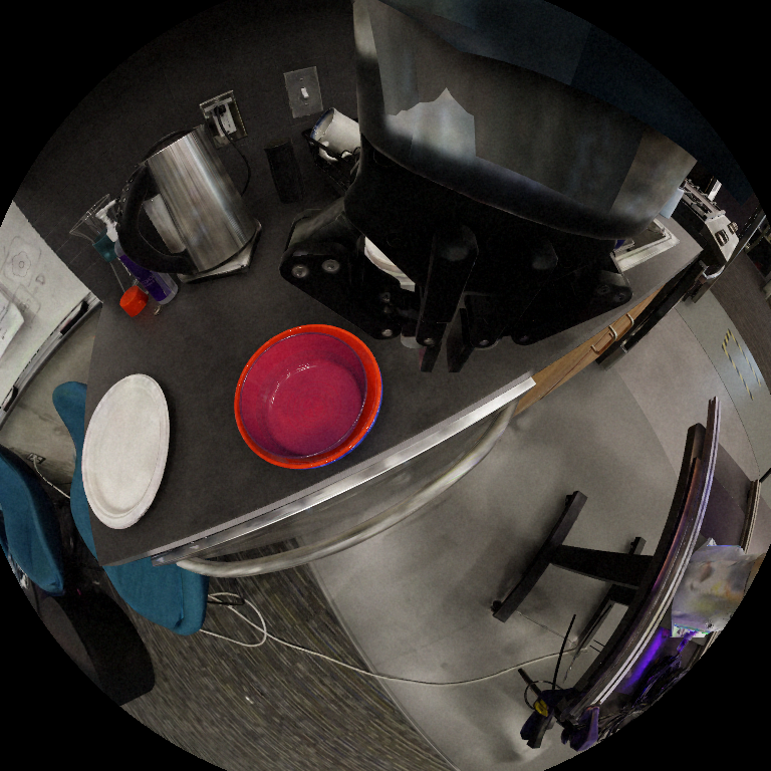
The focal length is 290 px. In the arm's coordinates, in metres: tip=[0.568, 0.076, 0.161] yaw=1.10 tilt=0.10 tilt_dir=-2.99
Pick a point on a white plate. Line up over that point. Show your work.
White plate: at (139, 412)
Where the gripper would land: (425, 419)
Error right in the picture ≈ -0.394 m
Error up in the picture ≈ -0.002 m
Picture right, in the arm's axes = (cos(yaw), sin(yaw)) = (cos(1.10), sin(1.10)) = (0.454, 0.891)
Picture up, in the arm's axes = (-sin(yaw), cos(yaw)) = (-0.891, 0.454)
Move = error right × picture right + error up × picture up = -0.394 × (0.454, 0.891) + (-0.002) × (-0.891, 0.454) = (-0.177, -0.352) m
Goal = tip + move = (0.568, 0.076) + (-0.177, -0.352) = (0.391, -0.276) m
Distance to move = √((-0.177)² + (-0.352)²) = 0.394 m
Already lined up (within 0.02 m)? 0.394 ≥ 0.02, so no
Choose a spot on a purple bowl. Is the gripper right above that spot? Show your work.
Purple bowl: at (275, 408)
Where the gripper would land: (425, 419)
Error right in the picture ≈ -0.154 m
Error up in the picture ≈ 0.007 m
Picture right, in the arm's axes = (cos(yaw), sin(yaw)) = (cos(1.10), sin(1.10)) = (0.454, 0.891)
Picture up, in the arm's axes = (-sin(yaw), cos(yaw)) = (-0.891, 0.454)
Move = error right × picture right + error up × picture up = -0.154 × (0.454, 0.891) + 0.007 × (-0.891, 0.454) = (-0.076, -0.134) m
Goal = tip + move = (0.568, 0.076) + (-0.076, -0.134) = (0.492, -0.058) m
Distance to move = √((-0.076)² + (-0.134)²) = 0.154 m
Lined up (within 0.02 m)? 0.154 ≥ 0.02, so no
